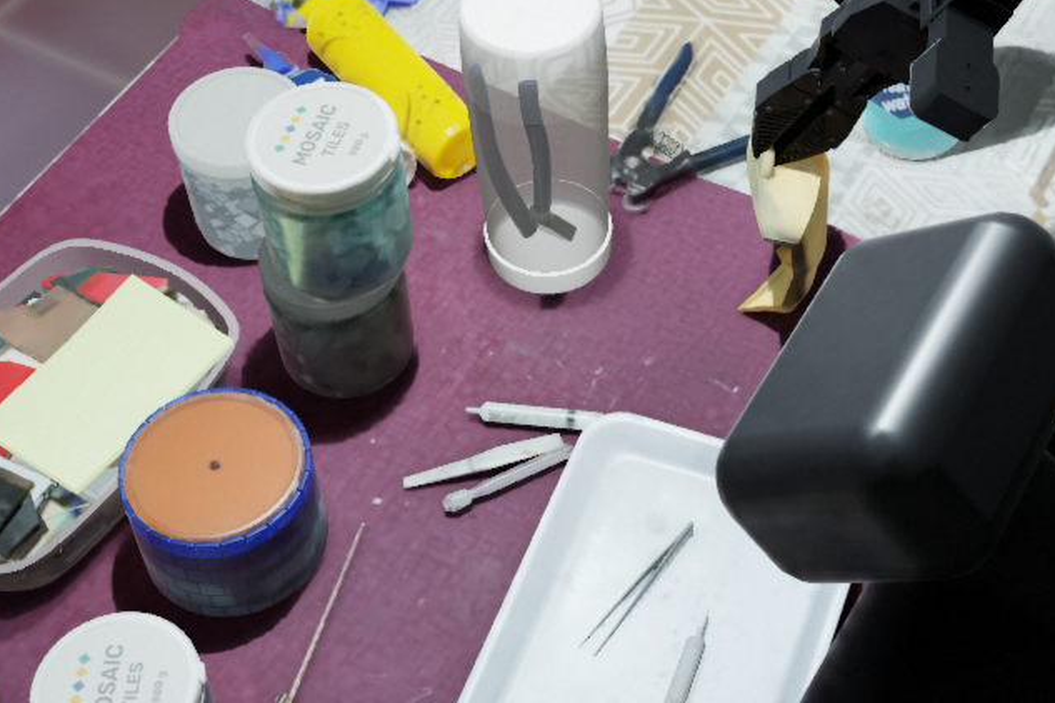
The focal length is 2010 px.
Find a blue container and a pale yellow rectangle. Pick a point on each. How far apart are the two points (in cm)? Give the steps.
Blue container: at (197, 462), depth ~ 131.8 cm
Pale yellow rectangle: at (89, 393), depth ~ 137.8 cm
Gap across the image ~ 9.7 cm
Depth gap = 137.8 - 131.8 = 6.0 cm
Distance = sqrt(gap across the image**2 + depth gap**2) = sqrt(9.7**2 + 6.0**2) = 11.4 cm
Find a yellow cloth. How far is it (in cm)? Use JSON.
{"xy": [799, 214], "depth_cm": 140.5}
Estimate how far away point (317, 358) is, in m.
1.425
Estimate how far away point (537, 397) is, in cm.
146.8
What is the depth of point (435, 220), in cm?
157.8
